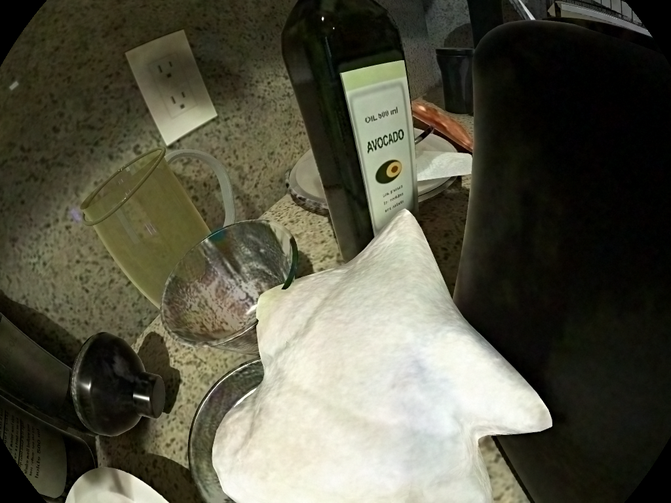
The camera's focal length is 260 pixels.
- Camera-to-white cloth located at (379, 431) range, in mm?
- About 73 millimetres.
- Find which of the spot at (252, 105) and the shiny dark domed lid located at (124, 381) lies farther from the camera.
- The spot at (252, 105).
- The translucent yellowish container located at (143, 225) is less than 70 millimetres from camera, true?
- No.
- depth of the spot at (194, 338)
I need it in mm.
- About 153 millimetres.
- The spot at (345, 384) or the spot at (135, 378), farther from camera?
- The spot at (135, 378).
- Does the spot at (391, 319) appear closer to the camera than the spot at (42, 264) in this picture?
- Yes.
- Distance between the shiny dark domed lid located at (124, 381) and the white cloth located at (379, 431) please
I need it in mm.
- About 190 millimetres.
